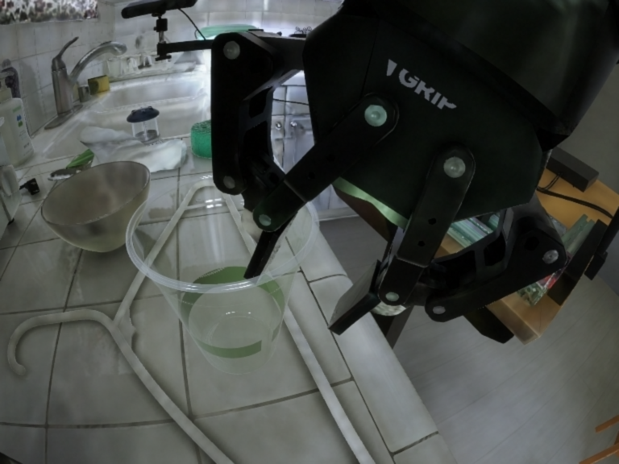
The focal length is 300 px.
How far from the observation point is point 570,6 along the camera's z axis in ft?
0.10

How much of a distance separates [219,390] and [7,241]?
35.0 cm

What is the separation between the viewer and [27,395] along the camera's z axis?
0.436 feet

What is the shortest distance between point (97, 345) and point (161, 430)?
0.09 metres

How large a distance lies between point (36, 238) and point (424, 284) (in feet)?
1.34

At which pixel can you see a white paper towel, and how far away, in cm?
(166, 152), 39.2 cm

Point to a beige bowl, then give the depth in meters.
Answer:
(83,208), 0.280 meters

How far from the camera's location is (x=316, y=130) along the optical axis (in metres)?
0.09

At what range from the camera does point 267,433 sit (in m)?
0.16

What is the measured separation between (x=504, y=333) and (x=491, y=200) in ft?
1.29

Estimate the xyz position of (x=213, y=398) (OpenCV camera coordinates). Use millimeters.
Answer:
(-62, 108, 171)

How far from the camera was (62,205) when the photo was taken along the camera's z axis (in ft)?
0.83

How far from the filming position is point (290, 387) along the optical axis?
18.4 cm

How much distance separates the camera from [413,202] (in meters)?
0.09

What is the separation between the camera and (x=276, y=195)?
0.10 metres

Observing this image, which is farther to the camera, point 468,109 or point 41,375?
point 41,375

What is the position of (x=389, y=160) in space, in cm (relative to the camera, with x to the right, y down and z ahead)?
(2.4, -2.1, 8.6)

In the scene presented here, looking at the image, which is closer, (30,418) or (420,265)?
(420,265)

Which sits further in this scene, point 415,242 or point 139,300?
point 139,300
